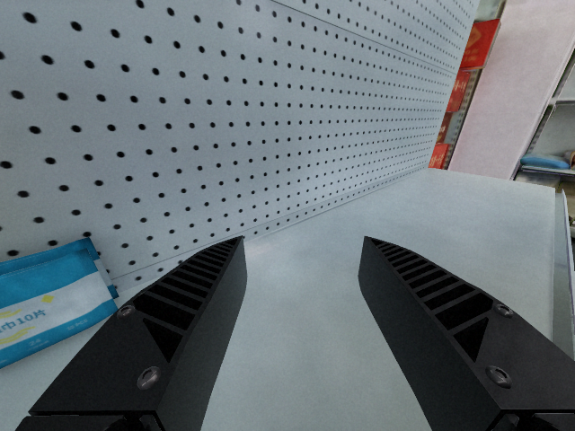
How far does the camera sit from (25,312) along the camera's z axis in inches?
6.58

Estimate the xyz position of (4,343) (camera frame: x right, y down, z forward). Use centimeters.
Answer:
(-22.7, 10.3, 16.5)

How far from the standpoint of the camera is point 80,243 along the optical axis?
0.197 m

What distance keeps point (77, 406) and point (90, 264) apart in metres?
0.211

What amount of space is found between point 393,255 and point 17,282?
0.263 metres

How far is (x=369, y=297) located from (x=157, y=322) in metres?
0.077

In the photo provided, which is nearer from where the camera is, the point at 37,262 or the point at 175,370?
the point at 175,370

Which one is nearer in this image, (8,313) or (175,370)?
(175,370)

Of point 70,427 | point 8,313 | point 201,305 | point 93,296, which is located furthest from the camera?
point 93,296

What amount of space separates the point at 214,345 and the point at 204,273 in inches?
0.85

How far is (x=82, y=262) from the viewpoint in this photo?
18.5cm

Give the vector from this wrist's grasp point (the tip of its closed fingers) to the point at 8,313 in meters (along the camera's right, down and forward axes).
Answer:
(-0.225, 0.058, 0.060)

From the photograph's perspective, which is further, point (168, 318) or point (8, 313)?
point (8, 313)

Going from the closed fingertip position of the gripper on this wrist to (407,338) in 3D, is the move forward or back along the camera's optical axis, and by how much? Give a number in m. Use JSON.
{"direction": "back", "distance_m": 0.039}

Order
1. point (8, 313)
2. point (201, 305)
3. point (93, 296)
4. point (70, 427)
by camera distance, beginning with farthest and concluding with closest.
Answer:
1. point (93, 296)
2. point (8, 313)
3. point (201, 305)
4. point (70, 427)

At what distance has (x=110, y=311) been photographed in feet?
0.702

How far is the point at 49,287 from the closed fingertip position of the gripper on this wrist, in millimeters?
220

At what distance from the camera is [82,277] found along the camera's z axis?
0.613 feet

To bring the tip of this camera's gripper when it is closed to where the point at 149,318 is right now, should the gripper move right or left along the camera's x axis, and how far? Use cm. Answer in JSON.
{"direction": "left", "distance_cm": 4.2}

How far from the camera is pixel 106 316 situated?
213mm

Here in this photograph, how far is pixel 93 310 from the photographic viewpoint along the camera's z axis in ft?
0.656

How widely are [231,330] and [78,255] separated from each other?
0.194 m

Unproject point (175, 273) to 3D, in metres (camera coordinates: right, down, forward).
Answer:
(-0.038, 0.020, 0.069)

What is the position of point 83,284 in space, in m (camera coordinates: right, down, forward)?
(-0.188, 0.063, 0.189)

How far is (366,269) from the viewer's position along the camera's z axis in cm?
9.0

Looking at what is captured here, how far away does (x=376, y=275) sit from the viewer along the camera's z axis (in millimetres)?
80

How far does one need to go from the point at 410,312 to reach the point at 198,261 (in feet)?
0.230
